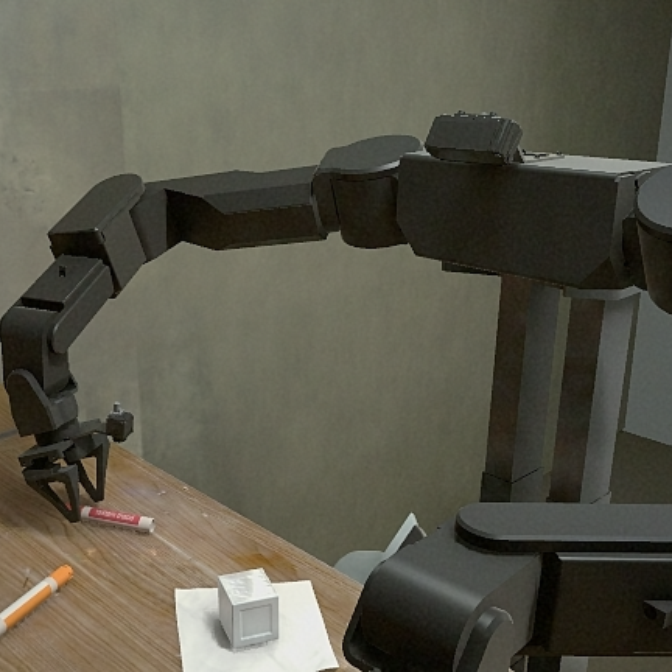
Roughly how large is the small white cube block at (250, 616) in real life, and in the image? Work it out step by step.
Actual size ≈ 6.9 cm
Endpoints: (242, 572), (255, 643)
Size in pixels = √((255 - 242)² + (643 - 572)²) = 72 px
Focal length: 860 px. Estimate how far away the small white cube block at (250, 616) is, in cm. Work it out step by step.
Distance = focal length × actual size / size in pixels = 860 × 6.9 / 72 = 82.4 cm
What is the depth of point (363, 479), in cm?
234.7
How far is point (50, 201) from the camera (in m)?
1.552
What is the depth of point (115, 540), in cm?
104.1
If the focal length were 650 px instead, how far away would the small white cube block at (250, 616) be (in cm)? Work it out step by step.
Distance = focal length × actual size / size in pixels = 650 × 6.9 / 72 = 62.3 cm
